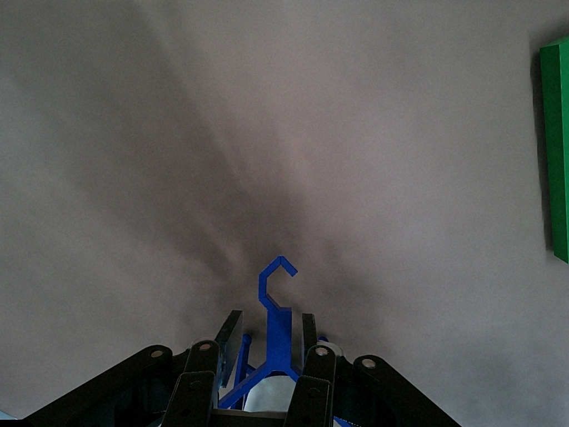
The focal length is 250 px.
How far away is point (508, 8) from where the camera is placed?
11.3 cm

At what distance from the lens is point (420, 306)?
0.19 metres

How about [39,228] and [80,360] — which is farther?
[80,360]

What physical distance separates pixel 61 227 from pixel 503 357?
0.37 m

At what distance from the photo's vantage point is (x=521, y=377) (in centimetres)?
22.4

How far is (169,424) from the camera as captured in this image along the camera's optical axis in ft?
0.21

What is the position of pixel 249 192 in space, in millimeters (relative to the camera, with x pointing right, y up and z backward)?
(-22, 13, -158)

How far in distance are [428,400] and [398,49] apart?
0.482 ft

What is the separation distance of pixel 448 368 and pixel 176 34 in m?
0.32

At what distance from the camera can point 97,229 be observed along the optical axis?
0.579 feet

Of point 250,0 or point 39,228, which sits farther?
point 39,228

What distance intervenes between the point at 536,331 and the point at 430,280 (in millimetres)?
107

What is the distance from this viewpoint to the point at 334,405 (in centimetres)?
9.8

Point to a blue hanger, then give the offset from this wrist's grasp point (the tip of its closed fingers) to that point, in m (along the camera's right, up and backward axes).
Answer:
(281, 345), offset (0.005, -0.005, 0.010)

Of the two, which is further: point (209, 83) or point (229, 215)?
point (229, 215)

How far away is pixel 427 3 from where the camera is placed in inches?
4.47

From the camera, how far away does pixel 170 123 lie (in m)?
0.14

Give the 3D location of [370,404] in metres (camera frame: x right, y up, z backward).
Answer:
(0.032, -0.071, -0.092)
